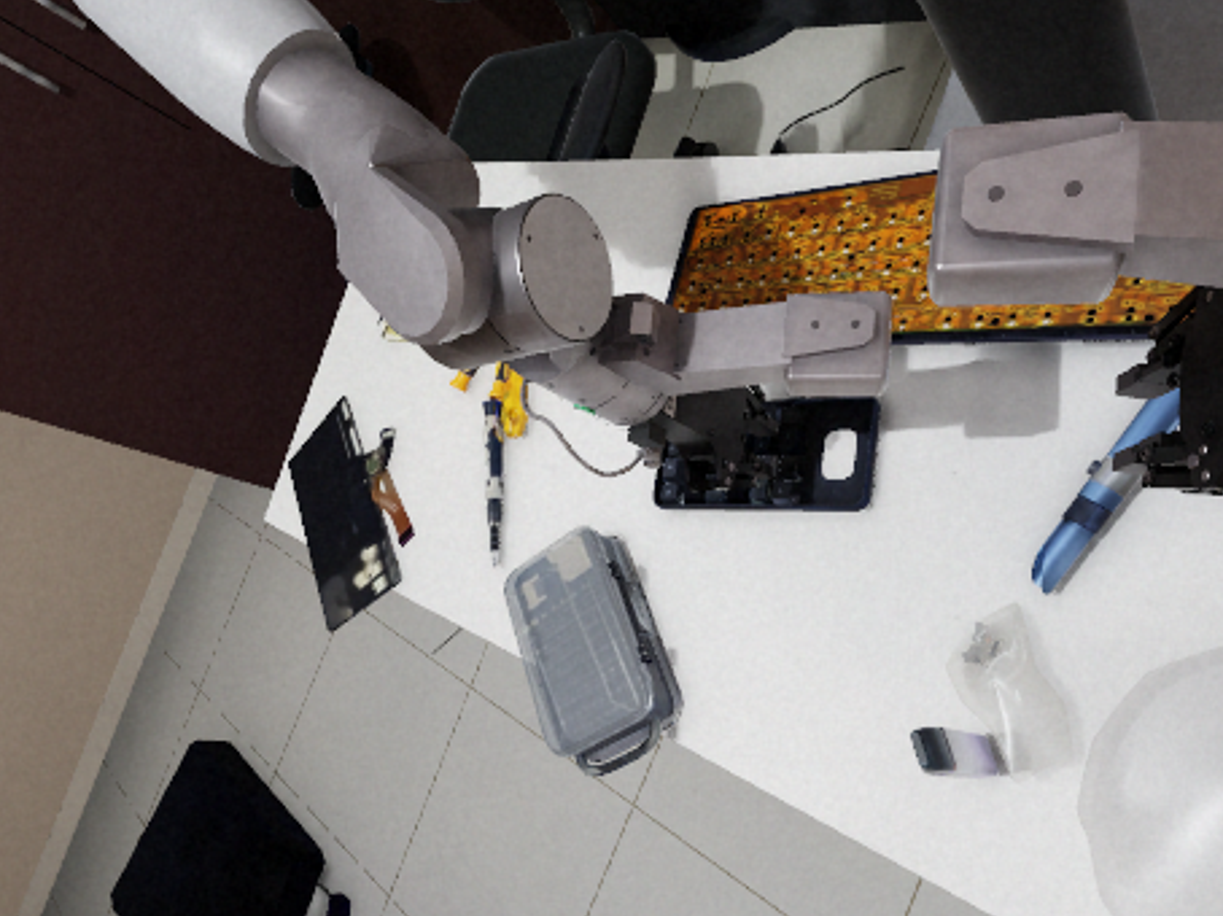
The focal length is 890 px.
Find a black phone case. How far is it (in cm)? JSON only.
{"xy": [852, 494], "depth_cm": 60.1}
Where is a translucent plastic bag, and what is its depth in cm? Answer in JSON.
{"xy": [1208, 788], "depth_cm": 41.8}
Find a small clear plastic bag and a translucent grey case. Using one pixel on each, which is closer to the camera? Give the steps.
Small clear plastic bag: at (1041, 728), depth: about 47.9 cm
Translucent grey case: at (599, 674), depth: about 64.9 cm
Depths: 47.9 < 64.9
Closer: small clear plastic bag
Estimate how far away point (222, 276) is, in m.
1.60
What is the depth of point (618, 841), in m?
1.51
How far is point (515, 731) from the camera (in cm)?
170.9
